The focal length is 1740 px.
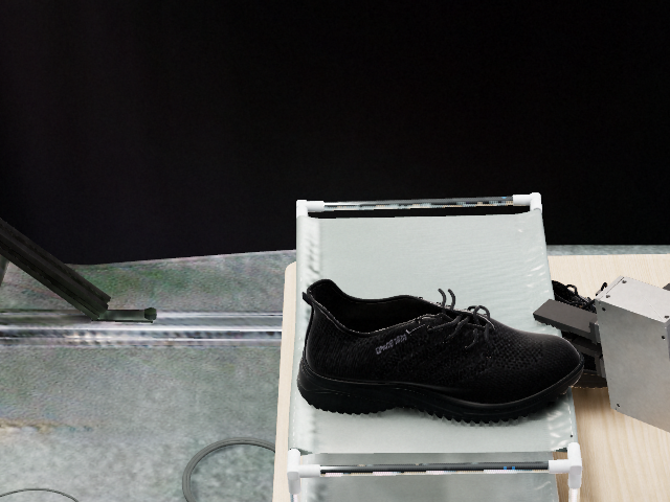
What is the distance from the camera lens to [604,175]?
3.209 metres

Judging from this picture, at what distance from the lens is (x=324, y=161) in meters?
3.198

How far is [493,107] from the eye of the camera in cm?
312.0

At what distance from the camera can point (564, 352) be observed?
1659mm

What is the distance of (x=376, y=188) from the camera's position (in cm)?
323.8

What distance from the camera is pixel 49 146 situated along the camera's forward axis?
3.142 m

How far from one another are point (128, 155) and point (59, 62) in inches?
8.69

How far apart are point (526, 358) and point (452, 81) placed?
1488 millimetres

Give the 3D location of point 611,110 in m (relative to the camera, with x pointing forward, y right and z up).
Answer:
(3.135, 0.498, 0.253)

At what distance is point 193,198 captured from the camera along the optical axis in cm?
320.8

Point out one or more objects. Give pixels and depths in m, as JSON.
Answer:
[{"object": "black sneaker", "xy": [389, 334], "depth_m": 1.634}]

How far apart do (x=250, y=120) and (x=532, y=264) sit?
1324 millimetres

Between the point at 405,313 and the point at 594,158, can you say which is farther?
the point at 594,158

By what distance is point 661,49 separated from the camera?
3.030m

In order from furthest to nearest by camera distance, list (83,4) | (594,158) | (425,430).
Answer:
1. (594,158)
2. (83,4)
3. (425,430)

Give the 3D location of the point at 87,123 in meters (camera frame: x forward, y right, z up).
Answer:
(3.085, -0.440, 0.226)

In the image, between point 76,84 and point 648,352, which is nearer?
point 648,352

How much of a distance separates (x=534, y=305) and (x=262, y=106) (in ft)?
4.483
